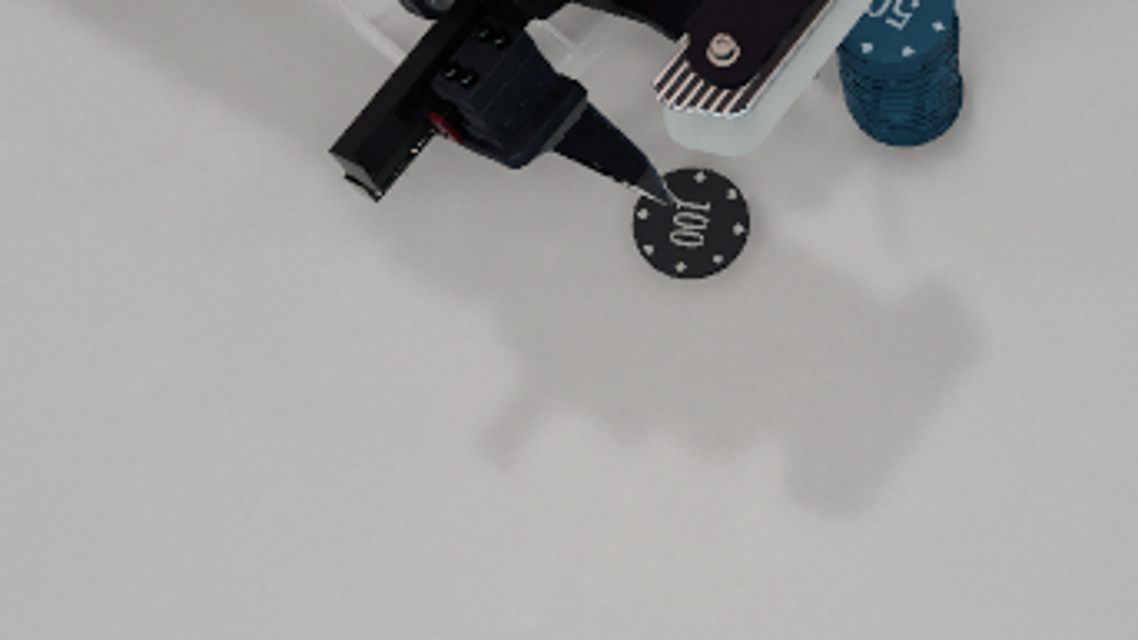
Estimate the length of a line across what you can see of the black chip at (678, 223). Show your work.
Physical span ≈ 3.8 cm
Opposite edges: (634, 223), (748, 223)
Span in the image = 748 − 634 = 114 px
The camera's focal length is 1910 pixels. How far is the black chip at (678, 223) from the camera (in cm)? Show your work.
Depth = focal length × physical span / span in the image = 1910 × 3.8 / 114 = 63.7 cm
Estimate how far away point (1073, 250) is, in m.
0.612
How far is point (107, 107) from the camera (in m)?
0.664
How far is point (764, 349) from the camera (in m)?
0.611
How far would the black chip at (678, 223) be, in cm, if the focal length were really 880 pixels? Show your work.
Depth = focal length × physical span / span in the image = 880 × 3.8 / 114 = 29.3 cm
